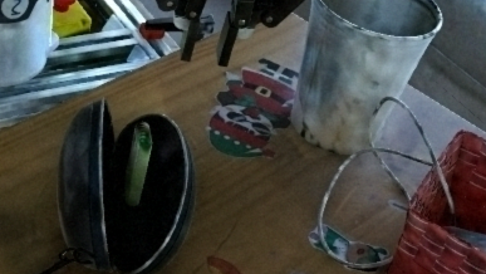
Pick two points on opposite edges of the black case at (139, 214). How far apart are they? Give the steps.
True size ≈ 10.2 cm
Opposite edges: (56, 191), (189, 229)
Size in pixels = √((189 − 56)² + (229 − 191)²) = 138 px
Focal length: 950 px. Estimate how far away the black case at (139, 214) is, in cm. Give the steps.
Depth = focal length × true size ÷ size in pixels = 950 × 10.2 ÷ 138 = 70.2 cm
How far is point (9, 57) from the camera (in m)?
1.13
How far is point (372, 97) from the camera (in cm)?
82.3
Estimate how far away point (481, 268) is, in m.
0.67
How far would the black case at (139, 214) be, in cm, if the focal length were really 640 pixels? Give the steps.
Depth = focal length × true size ÷ size in pixels = 640 × 10.2 ÷ 138 = 47.3 cm
